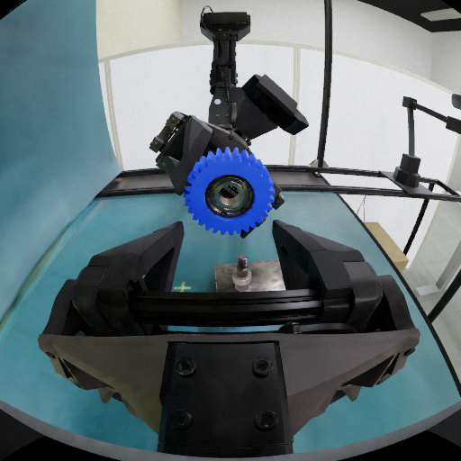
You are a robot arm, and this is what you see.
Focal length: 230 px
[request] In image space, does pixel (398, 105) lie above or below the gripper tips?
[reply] Above
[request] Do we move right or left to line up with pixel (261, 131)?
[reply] right
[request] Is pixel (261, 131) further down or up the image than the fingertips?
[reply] Up
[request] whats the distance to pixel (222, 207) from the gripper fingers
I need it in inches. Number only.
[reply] 0.7
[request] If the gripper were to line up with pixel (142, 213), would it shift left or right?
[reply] left
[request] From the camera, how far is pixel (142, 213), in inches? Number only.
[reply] 21.5
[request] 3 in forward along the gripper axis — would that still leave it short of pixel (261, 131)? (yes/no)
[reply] Yes
